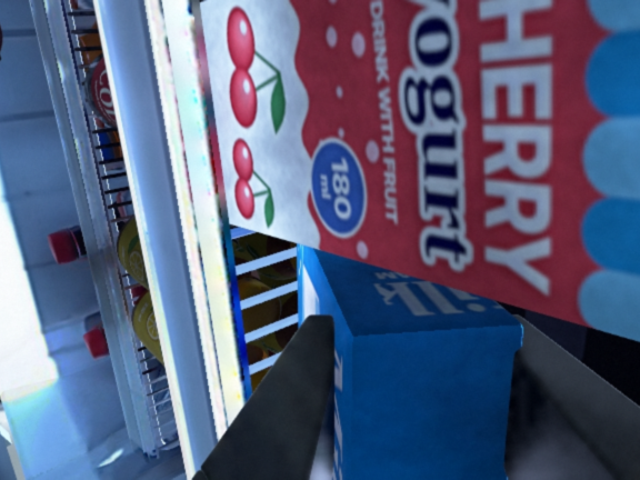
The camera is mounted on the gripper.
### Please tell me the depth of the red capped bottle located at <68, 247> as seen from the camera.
Around 50.7 cm.

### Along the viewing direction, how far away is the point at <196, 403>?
About 14.5 cm.

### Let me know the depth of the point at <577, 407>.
Depth: 6.1 cm.

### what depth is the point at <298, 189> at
I'd say 10.3 cm.

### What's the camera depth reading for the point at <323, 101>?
9.0 cm, roughly.

